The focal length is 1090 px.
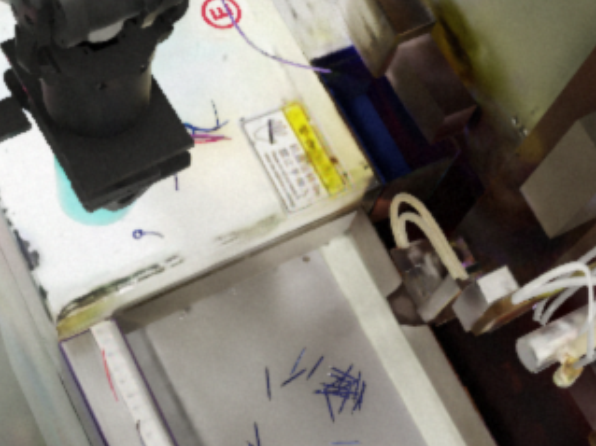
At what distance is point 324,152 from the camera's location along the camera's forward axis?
31.34 inches

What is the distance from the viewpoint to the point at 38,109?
59.9 centimetres

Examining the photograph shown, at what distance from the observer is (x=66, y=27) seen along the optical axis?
477 mm

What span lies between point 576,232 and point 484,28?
0.15 m

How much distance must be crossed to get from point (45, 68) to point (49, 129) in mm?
74

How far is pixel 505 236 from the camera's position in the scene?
76.8 cm

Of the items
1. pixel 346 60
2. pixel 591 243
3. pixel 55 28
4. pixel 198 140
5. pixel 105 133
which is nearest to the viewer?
pixel 55 28

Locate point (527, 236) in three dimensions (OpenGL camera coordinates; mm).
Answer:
(158, -9, -739)

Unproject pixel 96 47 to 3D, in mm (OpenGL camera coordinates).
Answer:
(-113, 99, -618)

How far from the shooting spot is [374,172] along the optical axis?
0.80 metres

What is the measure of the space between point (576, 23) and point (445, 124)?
0.15m

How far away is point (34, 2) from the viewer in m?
0.48

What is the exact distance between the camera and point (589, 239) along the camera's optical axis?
2.306 feet

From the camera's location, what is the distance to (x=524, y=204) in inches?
28.58

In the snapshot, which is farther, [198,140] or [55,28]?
[198,140]

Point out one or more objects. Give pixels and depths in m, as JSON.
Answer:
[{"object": "ruler rail", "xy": [131, 389], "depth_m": 0.729}]

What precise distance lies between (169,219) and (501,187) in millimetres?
230
